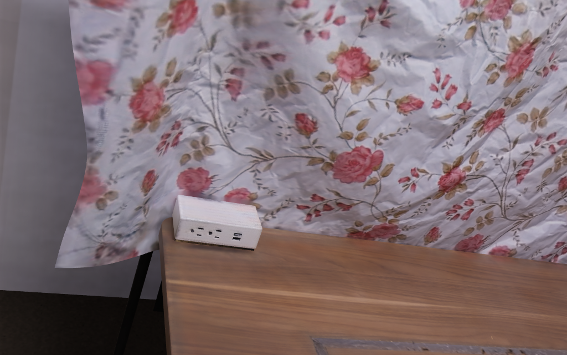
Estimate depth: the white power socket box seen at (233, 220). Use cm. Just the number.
103.7
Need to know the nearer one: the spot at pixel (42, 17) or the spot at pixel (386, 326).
spot at pixel (386, 326)
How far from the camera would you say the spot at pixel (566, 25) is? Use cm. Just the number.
101.2
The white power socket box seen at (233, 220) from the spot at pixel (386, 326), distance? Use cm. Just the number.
30.0
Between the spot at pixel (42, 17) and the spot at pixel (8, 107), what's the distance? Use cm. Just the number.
26.9
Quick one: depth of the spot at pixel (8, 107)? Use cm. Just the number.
167.7
